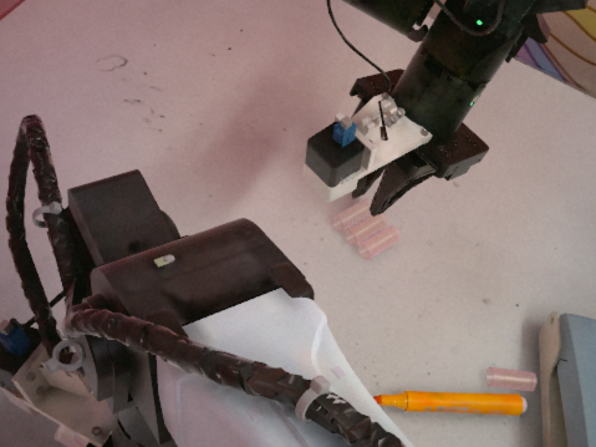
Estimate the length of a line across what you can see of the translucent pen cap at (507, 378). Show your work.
Real span ≈ 4.0 cm
Edge pixels: (485, 376), (537, 382)
Span in pixels = sqrt((537 - 485)^2 + (382 - 376)^2) = 52 px
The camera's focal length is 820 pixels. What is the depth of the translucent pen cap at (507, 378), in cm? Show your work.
Depth = focal length * real span / span in pixels = 820 * 4.0 / 52 = 63.1 cm
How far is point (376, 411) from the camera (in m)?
0.267
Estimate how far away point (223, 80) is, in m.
0.783
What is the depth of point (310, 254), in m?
0.688
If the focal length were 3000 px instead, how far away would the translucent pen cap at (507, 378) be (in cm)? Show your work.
Depth = focal length * real span / span in pixels = 3000 * 4.0 / 52 = 230.8 cm
